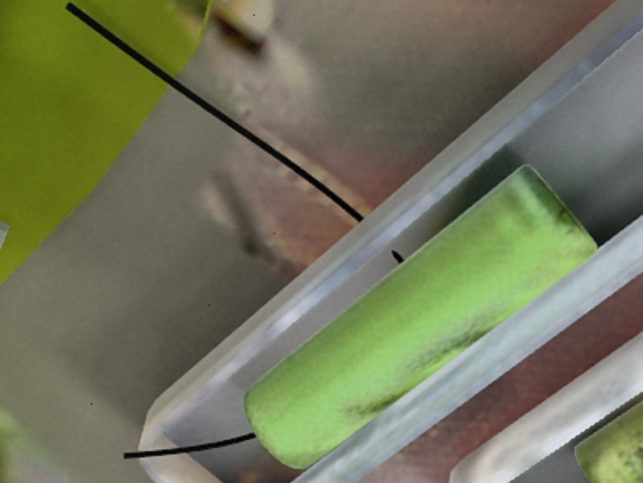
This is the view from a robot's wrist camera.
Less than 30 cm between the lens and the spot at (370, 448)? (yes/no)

yes

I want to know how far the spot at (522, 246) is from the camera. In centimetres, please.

10.9 cm

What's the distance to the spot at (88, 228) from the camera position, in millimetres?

126 mm

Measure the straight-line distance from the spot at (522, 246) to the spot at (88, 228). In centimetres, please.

6.1 cm

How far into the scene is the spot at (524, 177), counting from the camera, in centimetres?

11.1 cm

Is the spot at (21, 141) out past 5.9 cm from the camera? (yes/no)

yes

